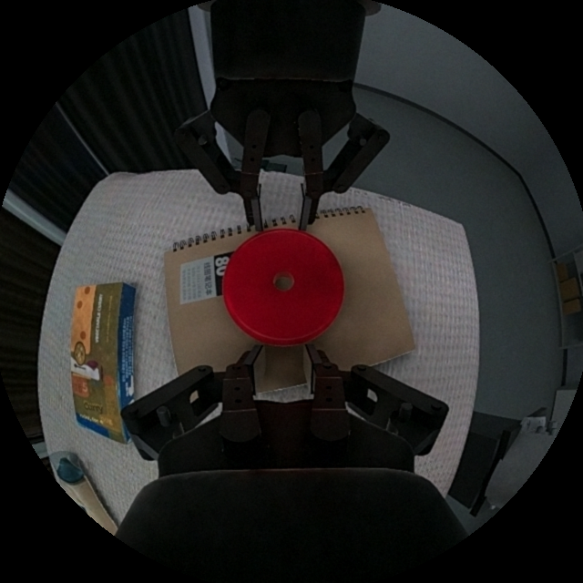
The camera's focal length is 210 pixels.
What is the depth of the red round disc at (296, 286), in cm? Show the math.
Real size ≈ 9.4 cm
Opposite edges: (222, 286), (344, 286)
Apparent size = 344 − 222 = 122 px
Depth = focal length × real size ÷ apparent size = 210 × 9.4 ÷ 122 = 16.2 cm
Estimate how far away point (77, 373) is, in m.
0.12
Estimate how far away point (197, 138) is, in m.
0.09
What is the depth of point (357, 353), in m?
0.16
